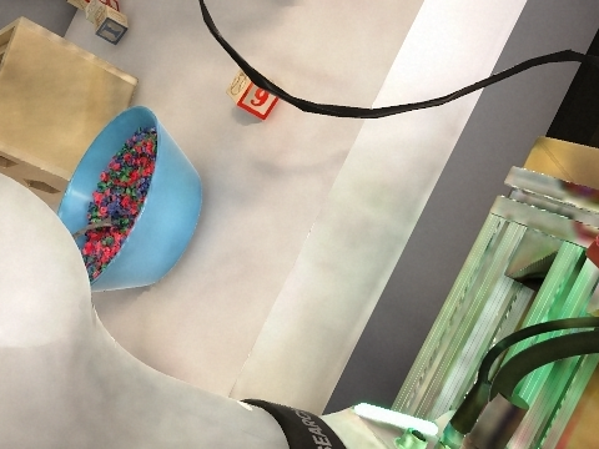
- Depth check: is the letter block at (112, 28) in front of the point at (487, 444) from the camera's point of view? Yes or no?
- No
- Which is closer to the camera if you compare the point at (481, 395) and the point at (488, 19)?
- The point at (481, 395)
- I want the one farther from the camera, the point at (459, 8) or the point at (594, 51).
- The point at (594, 51)
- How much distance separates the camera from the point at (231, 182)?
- 73.3 cm
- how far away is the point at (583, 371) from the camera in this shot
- 54.1 cm
